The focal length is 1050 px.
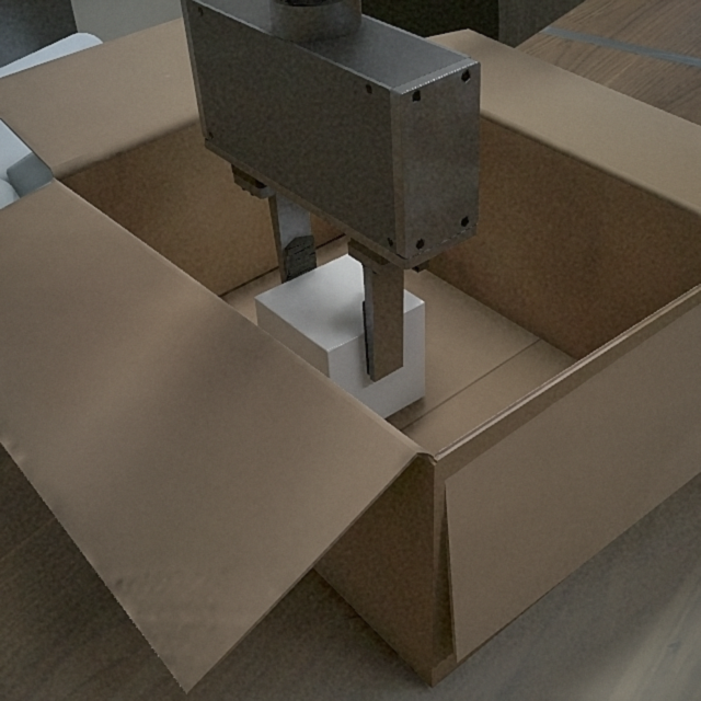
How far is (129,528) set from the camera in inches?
15.29

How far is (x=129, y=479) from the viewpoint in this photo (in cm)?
40.4

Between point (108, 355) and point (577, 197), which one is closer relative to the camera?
point (108, 355)

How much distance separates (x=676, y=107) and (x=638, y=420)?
1.660ft

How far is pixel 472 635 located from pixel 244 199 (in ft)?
1.107

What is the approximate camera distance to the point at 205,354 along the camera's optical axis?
0.437 meters

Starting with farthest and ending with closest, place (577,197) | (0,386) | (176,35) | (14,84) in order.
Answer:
(176,35) > (14,84) > (577,197) > (0,386)

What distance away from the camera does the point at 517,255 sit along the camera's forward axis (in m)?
0.614

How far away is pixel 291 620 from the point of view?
48.7 cm

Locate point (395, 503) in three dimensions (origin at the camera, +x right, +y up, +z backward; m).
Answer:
(0.018, -0.059, -0.408)

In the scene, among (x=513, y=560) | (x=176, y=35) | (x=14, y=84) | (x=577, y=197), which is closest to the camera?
(x=513, y=560)

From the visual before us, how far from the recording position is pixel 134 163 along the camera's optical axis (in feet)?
1.979

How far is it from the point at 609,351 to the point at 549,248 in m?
0.178

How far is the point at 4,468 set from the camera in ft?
1.898

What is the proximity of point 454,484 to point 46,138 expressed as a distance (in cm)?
34.3

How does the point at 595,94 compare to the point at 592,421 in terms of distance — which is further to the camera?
the point at 595,94

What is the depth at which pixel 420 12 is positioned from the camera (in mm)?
2181

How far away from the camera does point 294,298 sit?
56.3cm

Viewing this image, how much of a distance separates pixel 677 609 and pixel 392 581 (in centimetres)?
13.9

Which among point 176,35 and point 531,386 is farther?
point 176,35

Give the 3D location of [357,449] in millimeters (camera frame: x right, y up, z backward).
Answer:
(3, -36, -382)

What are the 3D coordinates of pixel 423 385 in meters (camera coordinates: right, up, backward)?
(0.041, -0.019, -0.589)

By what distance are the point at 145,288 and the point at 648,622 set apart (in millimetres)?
273
